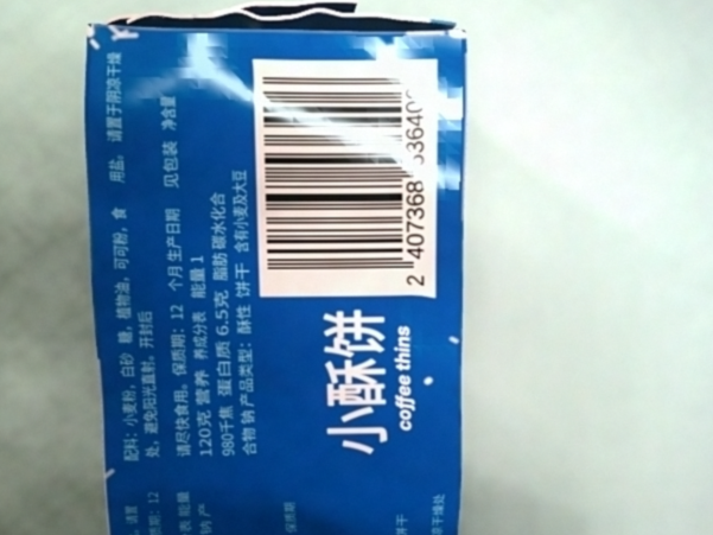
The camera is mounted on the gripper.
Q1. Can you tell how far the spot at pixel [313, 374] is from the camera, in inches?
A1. 4.9 in

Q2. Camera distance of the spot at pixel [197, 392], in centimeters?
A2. 12.2 cm

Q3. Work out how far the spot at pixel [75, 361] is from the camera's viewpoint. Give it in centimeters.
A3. 18.0 cm

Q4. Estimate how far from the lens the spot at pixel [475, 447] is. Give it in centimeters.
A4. 18.5 cm

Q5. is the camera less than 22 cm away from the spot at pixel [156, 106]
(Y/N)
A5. Y

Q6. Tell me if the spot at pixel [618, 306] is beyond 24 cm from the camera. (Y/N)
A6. N

